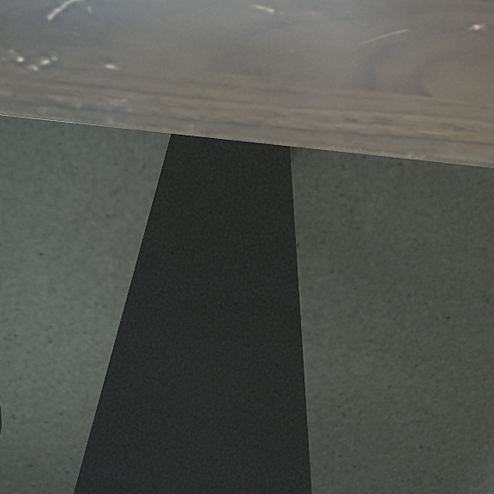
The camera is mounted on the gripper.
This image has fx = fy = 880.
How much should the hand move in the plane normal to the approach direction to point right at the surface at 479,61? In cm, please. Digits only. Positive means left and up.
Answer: (-8.2, -3.9)
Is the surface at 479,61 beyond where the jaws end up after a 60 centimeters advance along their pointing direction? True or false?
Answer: false
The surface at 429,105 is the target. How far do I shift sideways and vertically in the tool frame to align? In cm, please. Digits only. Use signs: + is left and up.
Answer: (-6.1, -5.9)
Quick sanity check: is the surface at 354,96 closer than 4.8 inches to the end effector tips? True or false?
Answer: false
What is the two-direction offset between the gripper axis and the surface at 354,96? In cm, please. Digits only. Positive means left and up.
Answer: (-2.7, -5.4)
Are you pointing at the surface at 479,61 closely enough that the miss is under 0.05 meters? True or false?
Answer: false
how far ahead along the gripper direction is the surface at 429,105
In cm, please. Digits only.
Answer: 27.9
